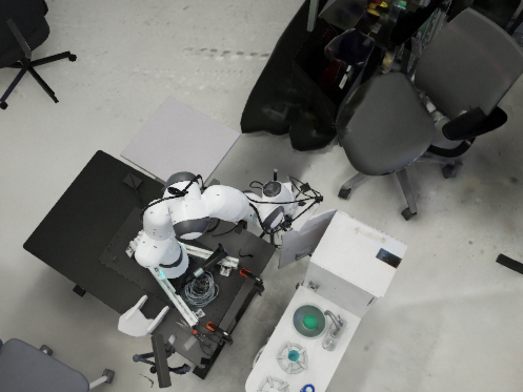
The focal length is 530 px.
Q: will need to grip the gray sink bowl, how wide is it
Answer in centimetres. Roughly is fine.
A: approximately 17 cm
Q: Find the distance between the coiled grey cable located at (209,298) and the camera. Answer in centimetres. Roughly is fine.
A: approximately 220 cm
